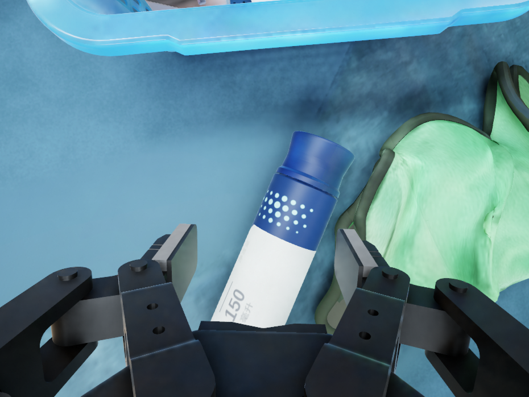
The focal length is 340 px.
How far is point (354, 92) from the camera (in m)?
0.270
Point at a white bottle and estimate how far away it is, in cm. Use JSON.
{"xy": [272, 296], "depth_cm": 21.5}
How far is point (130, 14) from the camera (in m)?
0.155
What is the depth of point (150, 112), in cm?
26.1
